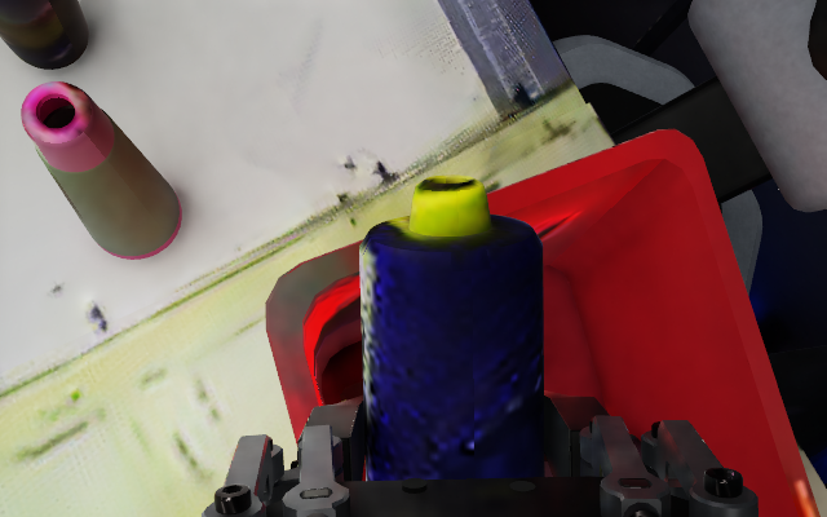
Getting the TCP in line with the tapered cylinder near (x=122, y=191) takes 15 centimeters left and 6 centimeters up.
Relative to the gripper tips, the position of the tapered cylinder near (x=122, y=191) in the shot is higher.
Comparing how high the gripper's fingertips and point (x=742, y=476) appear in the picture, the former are higher.
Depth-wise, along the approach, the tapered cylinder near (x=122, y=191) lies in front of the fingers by 11 centimeters.
